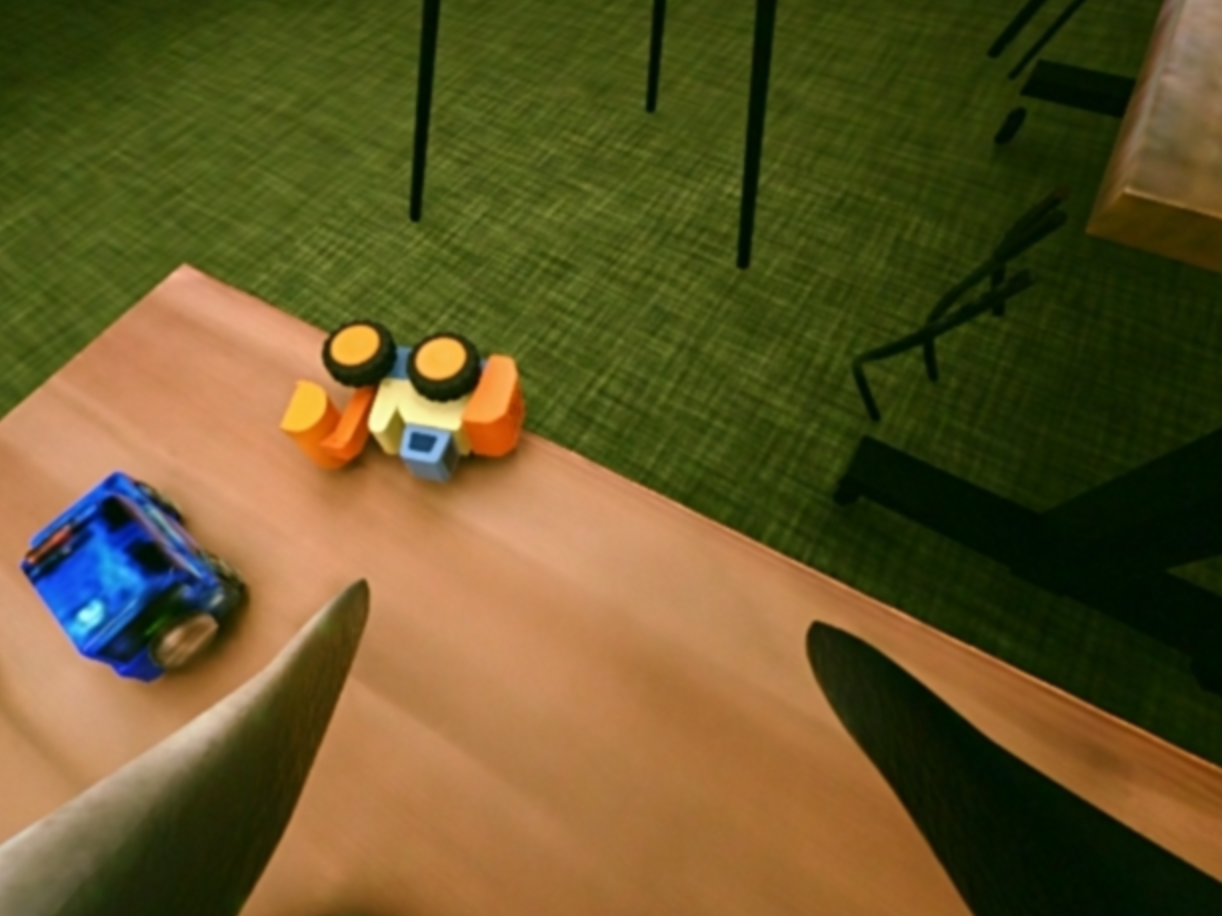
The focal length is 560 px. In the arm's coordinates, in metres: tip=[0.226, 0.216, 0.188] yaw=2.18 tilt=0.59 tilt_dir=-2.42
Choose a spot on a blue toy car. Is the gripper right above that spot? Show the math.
Blue toy car: at (87, 557)
Spot straight below the gripper: (585, 681)
Error right in the picture ≈ -0.193 m
Error up in the picture ≈ 0.041 m
Picture right, in the arm's axes = (cos(yaw), sin(yaw)) = (cos(2.18), sin(2.18)) = (-0.572, 0.820)
Picture up, in the arm's axes = (-sin(yaw), cos(yaw)) = (-0.820, -0.572)
Move = error right × picture right + error up × picture up = -0.193 × (-0.572, 0.820) + 0.041 × (-0.820, -0.572) = (0.077, -0.182) m
New position = tip + move = (0.226, 0.216) + (0.077, -0.182) = (0.303, 0.034) m
Length of the move = √(0.077² + (-0.182)²) = 0.198 m
Lined up (within 0.02 m)? 0.198 ≥ 0.02, so no
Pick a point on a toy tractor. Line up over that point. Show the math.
Toy tractor: at (467, 407)
Spot straight below the gripper: (585, 681)
Error right in the picture ≈ -0.049 m
Error up in the picture ≈ 0.108 m
Picture right, in the arm's axes = (cos(yaw), sin(yaw)) = (cos(2.18), sin(2.18)) = (-0.572, 0.820)
Picture up, in the arm's axes = (-sin(yaw), cos(yaw)) = (-0.820, -0.572)
Move = error right × picture right + error up × picture up = -0.049 × (-0.572, 0.820) + 0.108 × (-0.820, -0.572) = (-0.061, -0.102) m
New position = tip + move = (0.226, 0.216) + (-0.061, -0.102) = (0.165, 0.114) m
Length of the move = √((-0.061)² + (-0.102)²) = 0.119 m
Lined up to begin with (within 0.02 m)? 0.119 ≥ 0.02, so no
